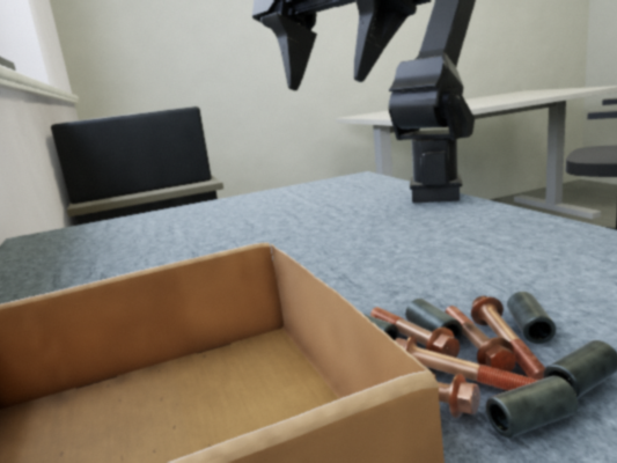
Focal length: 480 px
Q1. As seen in the photo, which lies farther from the camera: the dark grey sleeve at pixel (526,405) or pixel (395,308)?
A1. pixel (395,308)

Q2. Estimate depth: the copper bolt at pixel (463,394). I need it in centimeters. Roughly is fine. Digits only.
A2. 22

Q3. Guess how far pixel (20,256) is from the lens. I need it in centimeters. Roughly is fine. Digits only.
A3. 59

Q4. Which has the larger depth value, pixel (375,351) or pixel (308,284)?
A4. pixel (308,284)

Q5. Distance of pixel (483,220) from the lens? I need it in centimeters. Roughly is fine. Digits only.
A5. 52

Q6. How far is pixel (442,331) from me, looking through this camera? I need it in centimeters. Roughly is fine. Digits only.
A6. 27

